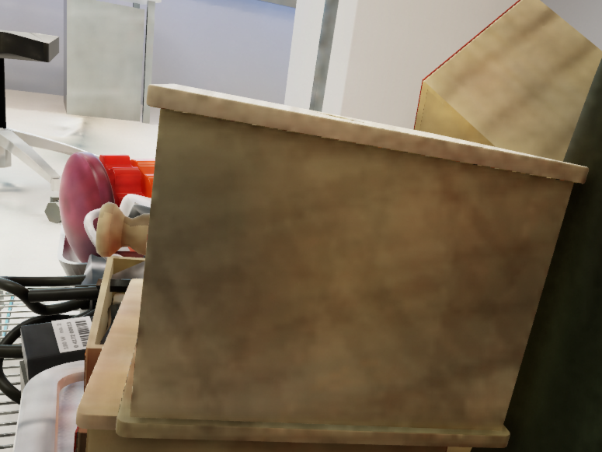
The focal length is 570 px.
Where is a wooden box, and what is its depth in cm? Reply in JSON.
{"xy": [428, 324], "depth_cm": 20.4}
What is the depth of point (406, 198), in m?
0.19
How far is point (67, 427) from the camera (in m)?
0.36
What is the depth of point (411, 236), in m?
0.19
